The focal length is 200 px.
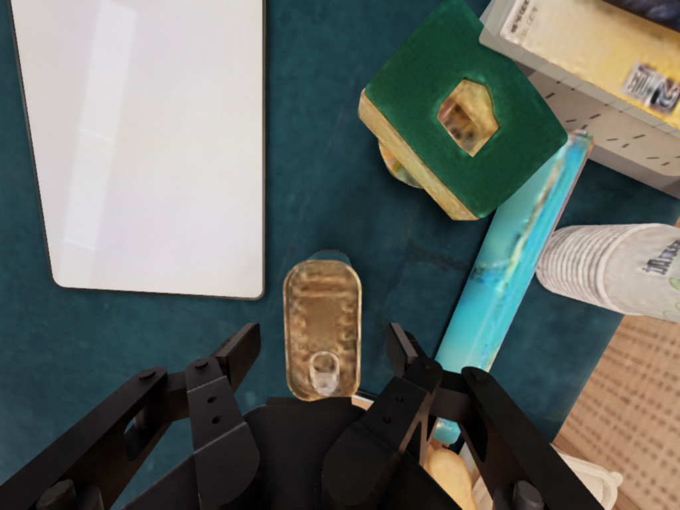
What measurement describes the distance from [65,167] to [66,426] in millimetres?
307

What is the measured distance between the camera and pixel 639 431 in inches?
15.53

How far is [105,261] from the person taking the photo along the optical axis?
0.685 ft

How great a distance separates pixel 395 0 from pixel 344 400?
303 millimetres

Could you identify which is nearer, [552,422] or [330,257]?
[330,257]

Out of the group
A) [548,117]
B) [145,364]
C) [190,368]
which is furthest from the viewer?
[145,364]

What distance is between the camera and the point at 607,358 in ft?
1.535

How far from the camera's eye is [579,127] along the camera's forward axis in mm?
167

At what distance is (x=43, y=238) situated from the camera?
211 millimetres

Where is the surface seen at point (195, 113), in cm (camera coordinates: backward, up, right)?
(-18.8, 13.3, -13.6)

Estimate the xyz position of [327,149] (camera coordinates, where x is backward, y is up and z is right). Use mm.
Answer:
(-196, 103, -12)

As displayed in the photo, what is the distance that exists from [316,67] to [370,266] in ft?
0.646

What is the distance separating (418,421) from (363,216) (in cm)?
17.0

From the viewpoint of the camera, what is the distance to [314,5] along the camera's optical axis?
7.04 inches

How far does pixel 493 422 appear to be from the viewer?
6.3cm

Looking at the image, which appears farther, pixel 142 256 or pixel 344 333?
pixel 142 256

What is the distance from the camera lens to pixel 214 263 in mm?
208
